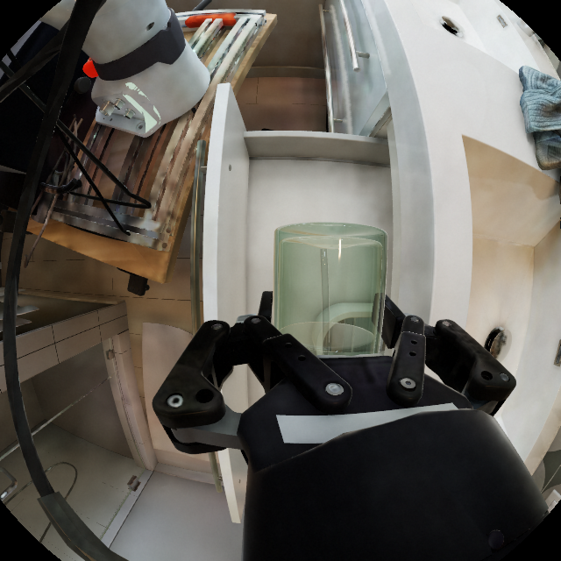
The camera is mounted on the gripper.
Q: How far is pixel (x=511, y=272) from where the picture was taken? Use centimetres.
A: Estimated at 30.9 cm.
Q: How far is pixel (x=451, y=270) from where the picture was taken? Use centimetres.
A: Estimated at 18.7 cm.
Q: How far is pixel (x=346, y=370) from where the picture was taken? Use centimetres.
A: Estimated at 8.6 cm.
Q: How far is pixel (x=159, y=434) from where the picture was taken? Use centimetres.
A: Estimated at 116.9 cm.
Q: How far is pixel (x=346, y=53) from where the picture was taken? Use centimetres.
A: Estimated at 36.9 cm.
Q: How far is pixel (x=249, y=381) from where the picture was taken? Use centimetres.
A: Estimated at 47.6 cm.
